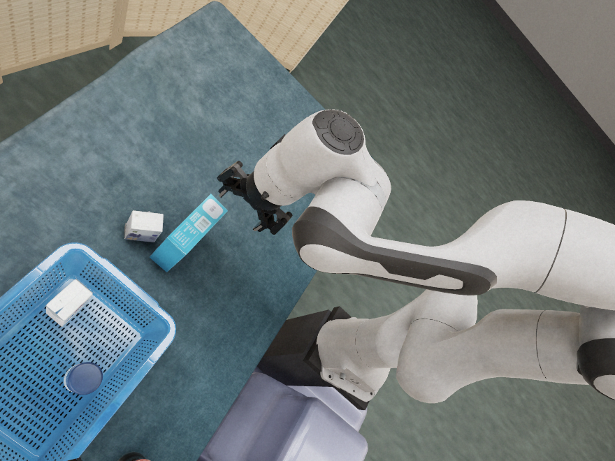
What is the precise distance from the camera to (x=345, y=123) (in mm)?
542

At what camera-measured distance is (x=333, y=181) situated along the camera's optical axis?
583 millimetres

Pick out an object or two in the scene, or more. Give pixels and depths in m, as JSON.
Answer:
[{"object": "teal cookie box", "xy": [165, 255], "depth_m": 0.872}, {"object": "white milk carton", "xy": [67, 297], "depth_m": 0.729}]

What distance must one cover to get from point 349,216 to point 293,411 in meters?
0.68

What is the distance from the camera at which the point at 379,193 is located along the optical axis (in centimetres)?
58.5

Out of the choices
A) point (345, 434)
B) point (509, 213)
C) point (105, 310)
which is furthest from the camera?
point (345, 434)

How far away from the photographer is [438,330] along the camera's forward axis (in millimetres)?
774

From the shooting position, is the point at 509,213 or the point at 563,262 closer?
the point at 563,262

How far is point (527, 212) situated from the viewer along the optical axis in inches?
20.14

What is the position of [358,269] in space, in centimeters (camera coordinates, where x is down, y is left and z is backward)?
(5.1, -6.6, -55.0)

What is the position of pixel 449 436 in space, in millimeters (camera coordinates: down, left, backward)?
(1030, -712, -2154)

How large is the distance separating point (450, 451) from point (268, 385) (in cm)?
142.2

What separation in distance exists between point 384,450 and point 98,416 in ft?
5.13

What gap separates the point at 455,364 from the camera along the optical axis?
726 mm

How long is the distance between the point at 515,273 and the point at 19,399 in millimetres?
829

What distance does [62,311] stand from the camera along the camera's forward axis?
719 millimetres

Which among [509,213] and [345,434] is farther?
[345,434]

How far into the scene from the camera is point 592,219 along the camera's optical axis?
1.645 ft
